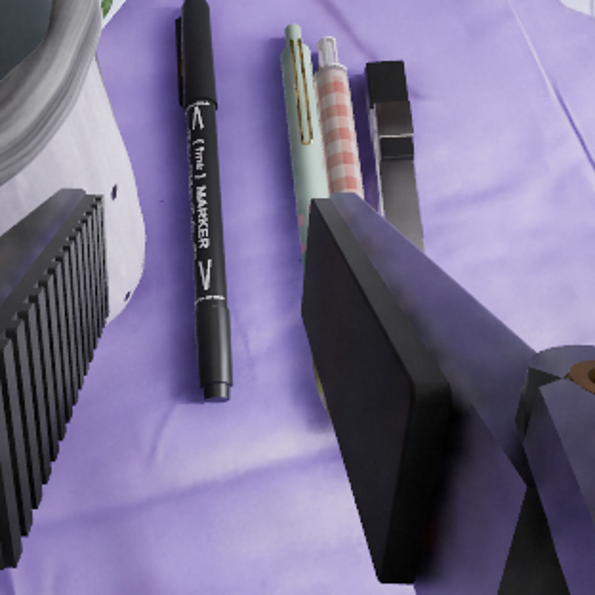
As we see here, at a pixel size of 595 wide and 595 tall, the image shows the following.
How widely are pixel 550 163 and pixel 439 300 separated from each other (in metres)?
0.173

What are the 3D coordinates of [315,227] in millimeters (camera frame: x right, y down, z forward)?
(2, -10, 104)

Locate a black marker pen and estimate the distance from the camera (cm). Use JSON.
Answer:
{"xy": [199, 58], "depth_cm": 22.0}

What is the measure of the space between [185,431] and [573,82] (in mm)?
163

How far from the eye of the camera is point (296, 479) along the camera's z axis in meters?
0.183

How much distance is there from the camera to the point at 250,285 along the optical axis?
0.204m

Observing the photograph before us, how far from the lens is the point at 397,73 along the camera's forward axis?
0.748ft

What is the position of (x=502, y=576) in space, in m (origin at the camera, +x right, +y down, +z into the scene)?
(0.012, 0.017, 0.043)

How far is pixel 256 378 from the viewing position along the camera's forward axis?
7.61 inches

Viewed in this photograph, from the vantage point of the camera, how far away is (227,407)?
0.621ft

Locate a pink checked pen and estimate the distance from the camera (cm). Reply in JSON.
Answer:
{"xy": [340, 136], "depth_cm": 21.4}

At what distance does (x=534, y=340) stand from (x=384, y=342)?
153 millimetres

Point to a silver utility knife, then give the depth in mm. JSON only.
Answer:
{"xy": [388, 138], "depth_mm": 218}

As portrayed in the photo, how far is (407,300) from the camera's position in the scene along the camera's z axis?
6.9 cm

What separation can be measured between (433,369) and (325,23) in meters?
0.209

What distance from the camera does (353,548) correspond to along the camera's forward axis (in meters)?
0.178

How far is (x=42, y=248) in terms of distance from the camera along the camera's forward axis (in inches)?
3.12
